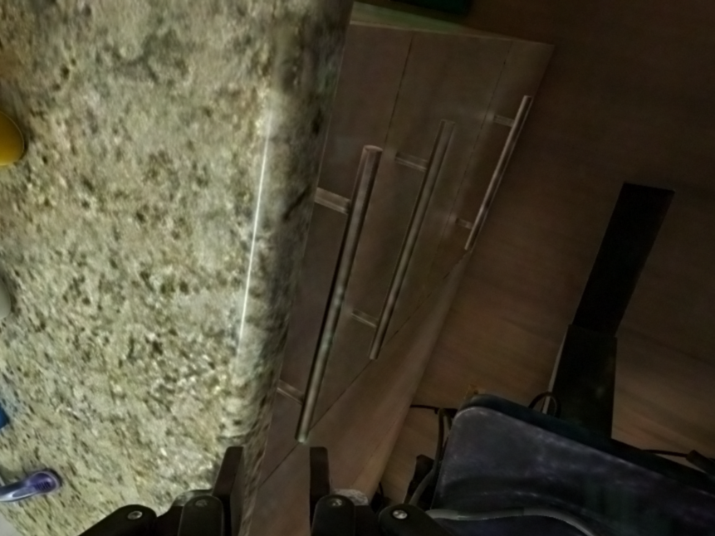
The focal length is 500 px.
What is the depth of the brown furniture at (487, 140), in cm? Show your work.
Actual span ≈ 34.7 cm
Opposite edges: (425, 298), (528, 41)
Span in pixels = √((528 − 425)² + (298 − 41)²) = 277 px
Depth = focal length × actual span / span in pixels = 500 × 34.7 / 277 = 62.6 cm
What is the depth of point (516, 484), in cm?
30.6
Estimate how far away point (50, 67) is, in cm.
21.2
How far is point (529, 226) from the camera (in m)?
0.936
